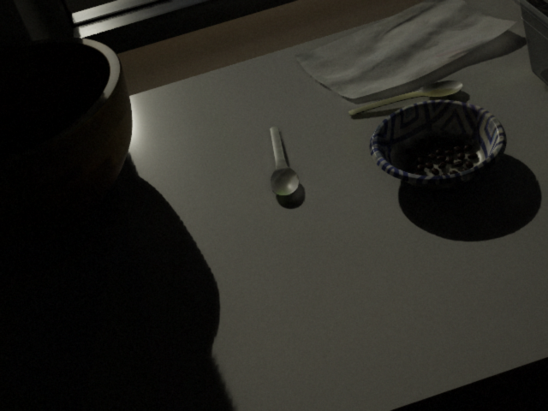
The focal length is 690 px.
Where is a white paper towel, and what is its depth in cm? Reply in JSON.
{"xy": [436, 32], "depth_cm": 102.1}
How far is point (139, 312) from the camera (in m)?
0.724
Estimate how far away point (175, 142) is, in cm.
94.8
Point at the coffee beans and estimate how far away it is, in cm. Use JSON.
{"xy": [439, 157], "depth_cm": 80.3}
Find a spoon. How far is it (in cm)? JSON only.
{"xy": [284, 187], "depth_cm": 82.6}
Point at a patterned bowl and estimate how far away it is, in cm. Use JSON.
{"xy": [488, 130], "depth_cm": 79.1}
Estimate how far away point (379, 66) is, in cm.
98.1
